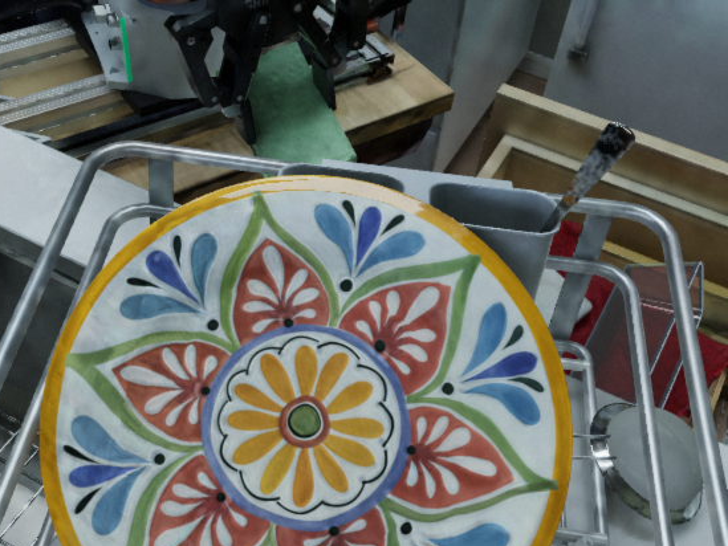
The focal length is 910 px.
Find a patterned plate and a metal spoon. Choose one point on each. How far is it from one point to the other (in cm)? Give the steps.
Patterned plate: pixel (275, 430), depth ≈ 46.1 cm
Metal spoon: pixel (598, 157), depth ≈ 45.6 cm
Gap in the image plane ≈ 21.3 cm
Depth gap = 46.1 - 45.6 = 0.5 cm
Total distance = √(gap in the image plane² + depth gap²) = √(21.3² + 0.5²) = 21.3 cm
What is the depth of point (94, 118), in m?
1.048
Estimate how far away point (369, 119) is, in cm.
109.4
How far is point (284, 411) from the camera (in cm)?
46.4
